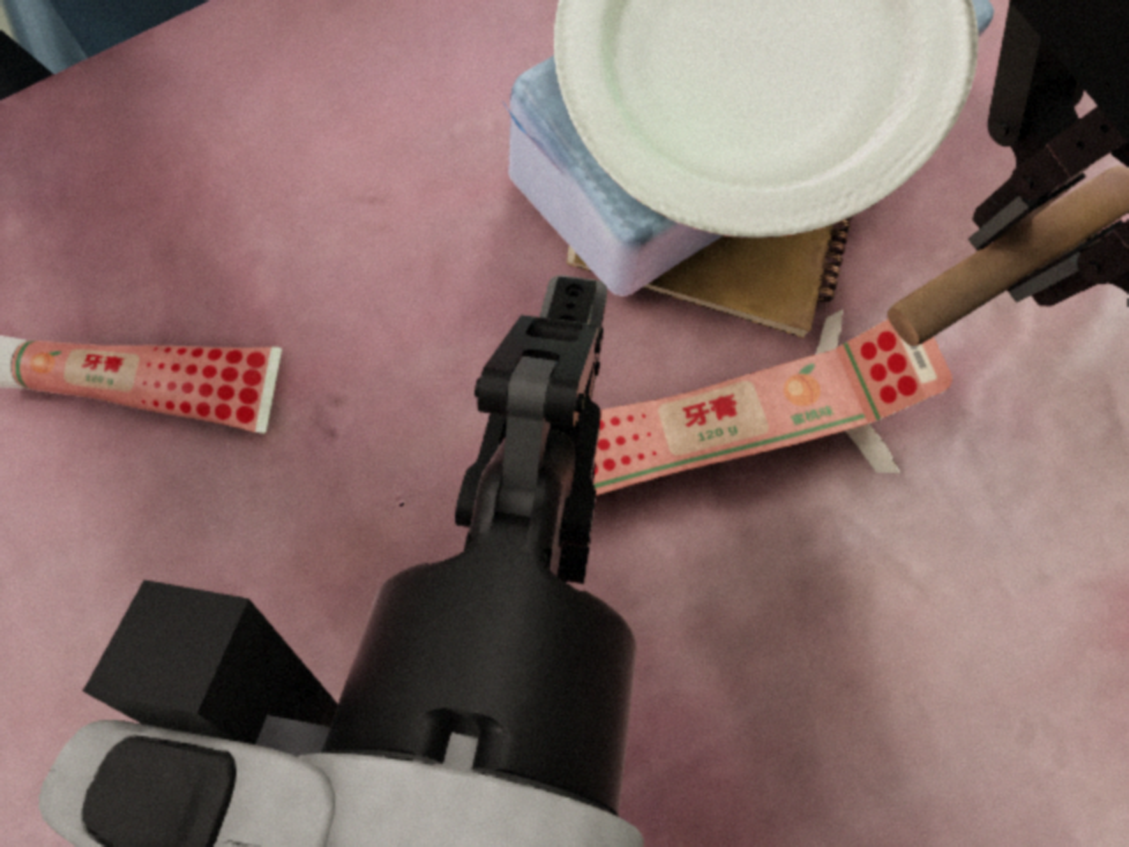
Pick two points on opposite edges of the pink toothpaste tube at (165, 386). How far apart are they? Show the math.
True span ≈ 14.1 cm
Endpoints: (17, 382), (273, 390)
Apparent span = √((273 - 17)² + (390 - 382)²) = 256 px
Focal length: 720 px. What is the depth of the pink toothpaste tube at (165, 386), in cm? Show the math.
Distance from the camera = focal length · true span / apparent span = 720 · 14.1 / 256 = 39.7 cm
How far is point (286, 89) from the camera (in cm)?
45.6
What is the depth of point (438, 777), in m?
0.14
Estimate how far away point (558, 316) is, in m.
0.25
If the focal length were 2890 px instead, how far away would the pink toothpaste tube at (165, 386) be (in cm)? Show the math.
Distance from the camera = focal length · true span / apparent span = 2890 · 14.1 / 256 = 159.2 cm
